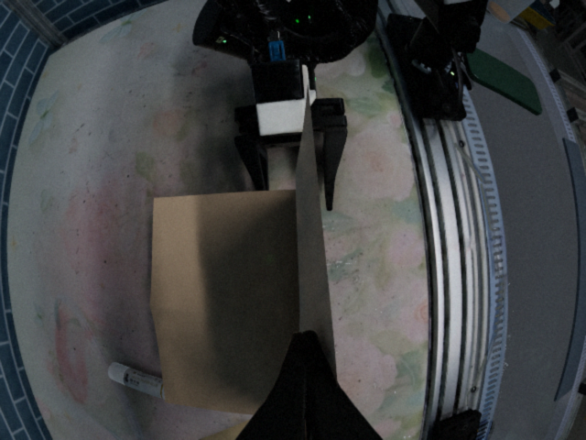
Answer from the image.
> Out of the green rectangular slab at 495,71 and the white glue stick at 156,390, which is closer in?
white glue stick
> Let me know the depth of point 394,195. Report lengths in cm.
28.0
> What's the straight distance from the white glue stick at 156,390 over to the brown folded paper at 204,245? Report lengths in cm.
20.2
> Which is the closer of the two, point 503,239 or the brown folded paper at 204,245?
brown folded paper at 204,245
